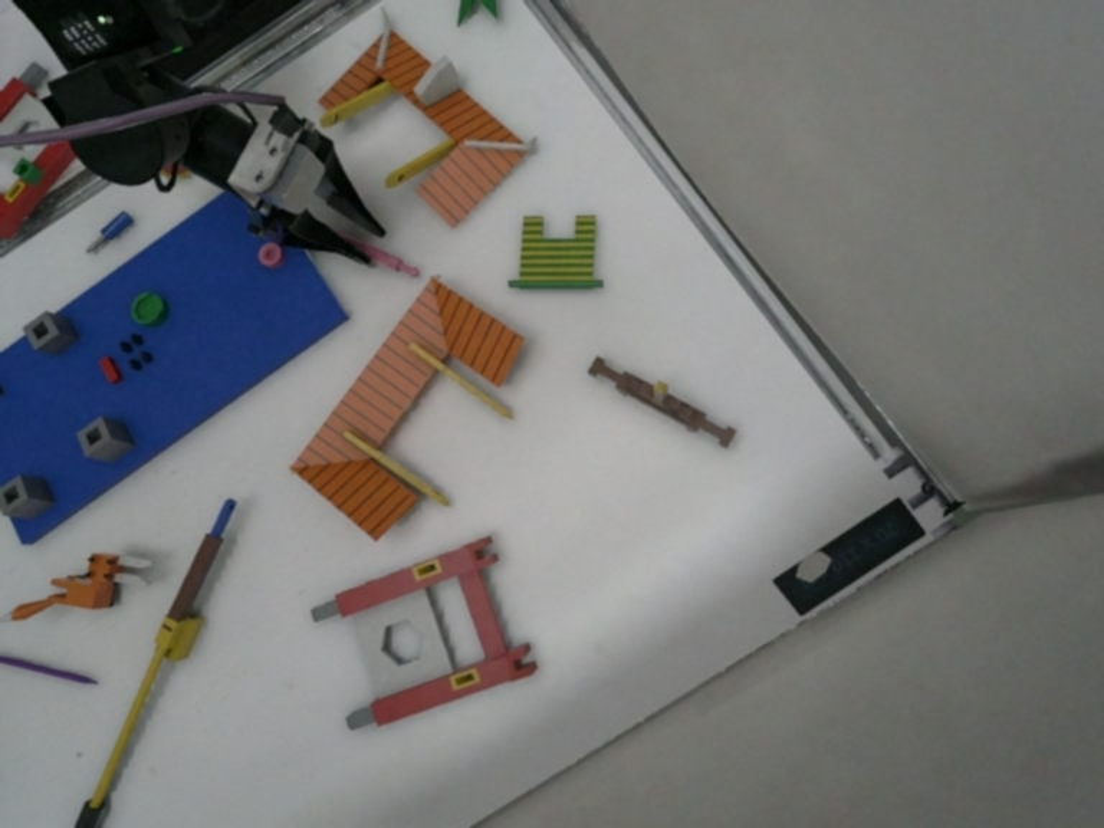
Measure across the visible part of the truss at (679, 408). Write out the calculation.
Physical span ~ 12.9 cm
Opposite edges: (593, 361), (732, 437)
Apparent span = sqrt((732 - 593)**2 + (437 - 361)**2) = 158 px
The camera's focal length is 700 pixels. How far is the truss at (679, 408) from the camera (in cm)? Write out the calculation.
Distance from the camera = focal length * physical span / apparent span = 700 * 12.9 / 158 = 57.2 cm
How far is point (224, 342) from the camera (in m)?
0.651
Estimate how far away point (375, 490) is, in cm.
58.0
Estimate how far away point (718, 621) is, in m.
0.556
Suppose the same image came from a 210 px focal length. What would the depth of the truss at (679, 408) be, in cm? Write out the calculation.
Distance from the camera = focal length * physical span / apparent span = 210 * 12.9 / 158 = 17.1 cm
